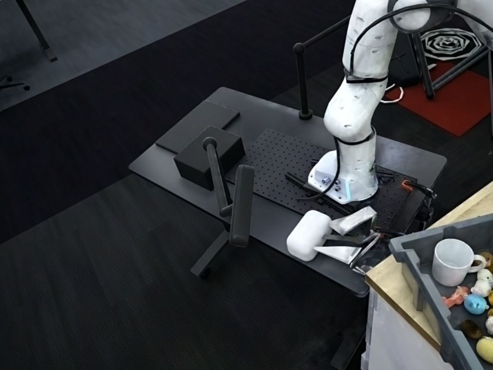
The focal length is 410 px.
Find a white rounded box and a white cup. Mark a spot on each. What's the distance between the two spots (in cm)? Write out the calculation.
White rounded box: pixel (314, 224), depth ≈ 121.2 cm
White cup: pixel (445, 265), depth ≈ 90.6 cm
Difference in the image plane ≈ 24.7 cm
Depth difference = 121.2 − 90.6 = 30.6 cm
Straight-line distance = √(difference in the image plane² + depth difference²) = √(24.7² + 30.6²) = 39.3 cm
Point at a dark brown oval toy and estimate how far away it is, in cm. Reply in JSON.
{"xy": [471, 329], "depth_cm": 86.2}
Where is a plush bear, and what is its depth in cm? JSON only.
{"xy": [480, 288], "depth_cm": 89.3}
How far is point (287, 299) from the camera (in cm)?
198.6
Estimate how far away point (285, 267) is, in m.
2.109
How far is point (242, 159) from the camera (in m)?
1.561
